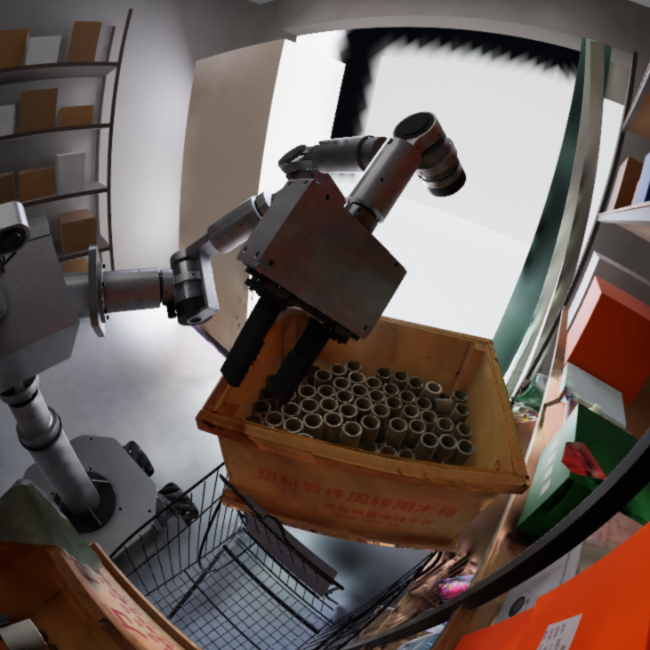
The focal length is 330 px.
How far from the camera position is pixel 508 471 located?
1.106ft

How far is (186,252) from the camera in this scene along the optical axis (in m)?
0.640

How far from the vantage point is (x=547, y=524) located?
32.5 centimetres

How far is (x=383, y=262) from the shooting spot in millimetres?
307

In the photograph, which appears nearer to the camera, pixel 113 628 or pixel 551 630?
pixel 551 630

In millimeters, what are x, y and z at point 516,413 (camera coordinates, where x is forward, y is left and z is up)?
(1201, -793, -367)

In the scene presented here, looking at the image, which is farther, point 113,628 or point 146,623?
point 146,623

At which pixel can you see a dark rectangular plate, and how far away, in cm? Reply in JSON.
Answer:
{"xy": [302, 566], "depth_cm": 48.8}

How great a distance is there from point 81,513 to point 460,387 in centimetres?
118.8

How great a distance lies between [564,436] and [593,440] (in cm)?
6.1

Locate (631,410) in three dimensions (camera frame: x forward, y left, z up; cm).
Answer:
(64.4, -87.0, -24.3)

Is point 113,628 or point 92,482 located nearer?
point 113,628

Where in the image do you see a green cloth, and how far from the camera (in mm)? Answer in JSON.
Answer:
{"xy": [15, 509], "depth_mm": 247}

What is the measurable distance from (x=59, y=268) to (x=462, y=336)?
70.9 centimetres

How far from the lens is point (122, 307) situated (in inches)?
22.04

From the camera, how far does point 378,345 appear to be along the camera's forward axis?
612 millimetres

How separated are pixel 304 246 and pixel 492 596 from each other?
15.72 inches

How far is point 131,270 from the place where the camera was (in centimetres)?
57.1

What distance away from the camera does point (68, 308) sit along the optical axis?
0.422m
